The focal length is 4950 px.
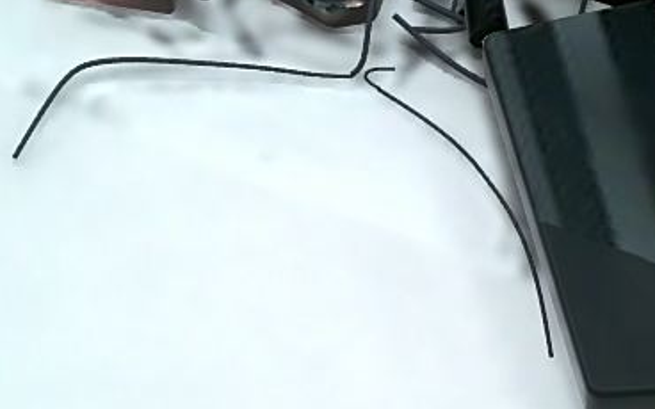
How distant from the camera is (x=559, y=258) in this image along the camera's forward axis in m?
3.248

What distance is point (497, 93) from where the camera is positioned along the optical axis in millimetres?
3310

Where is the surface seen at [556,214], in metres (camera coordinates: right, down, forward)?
(0.151, 0.006, 3.263)

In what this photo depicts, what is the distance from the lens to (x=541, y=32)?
10.905ft

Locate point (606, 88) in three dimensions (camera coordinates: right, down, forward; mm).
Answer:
(186, -78, 3302)

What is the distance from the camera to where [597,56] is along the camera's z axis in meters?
3.313

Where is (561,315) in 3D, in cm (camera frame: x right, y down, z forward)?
(15.3, 7.3, 324.1)

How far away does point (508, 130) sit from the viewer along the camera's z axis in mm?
3298

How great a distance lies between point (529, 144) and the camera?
328.7 centimetres

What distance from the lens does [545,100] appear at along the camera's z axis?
129.96 inches

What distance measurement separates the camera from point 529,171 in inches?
129.06

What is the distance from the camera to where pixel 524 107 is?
3300mm
